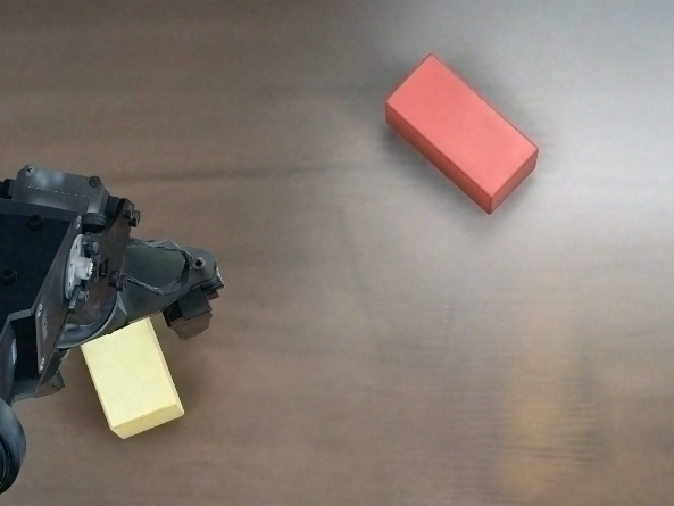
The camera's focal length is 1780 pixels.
Operator: Camera distance of the spot at 289,214, in cm? Number only.
Robot: 75.0
Operator: How far away does the yellow block located at 132,349 sit from the point where this was shot, in cm? Number only.
Robot: 71.2
Operator: how far is the spot at 437,28 from the red block located at 480,151 in real life
In cm, please. Number only.
Robot: 7.2
